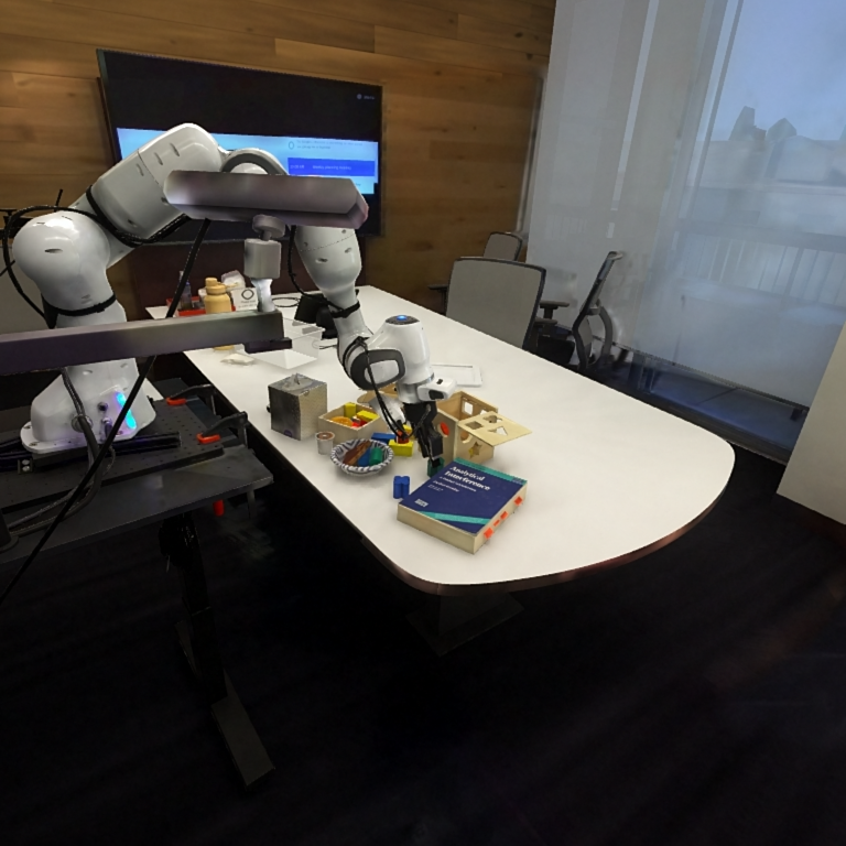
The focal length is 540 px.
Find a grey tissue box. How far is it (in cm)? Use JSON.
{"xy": [308, 394], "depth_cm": 139.9}
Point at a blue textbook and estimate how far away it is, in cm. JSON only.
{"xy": [466, 488], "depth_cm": 116.4}
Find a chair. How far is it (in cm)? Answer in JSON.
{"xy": [543, 348], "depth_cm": 303.8}
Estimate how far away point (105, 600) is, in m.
1.884
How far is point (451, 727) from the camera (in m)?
1.510
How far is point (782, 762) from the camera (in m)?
1.454
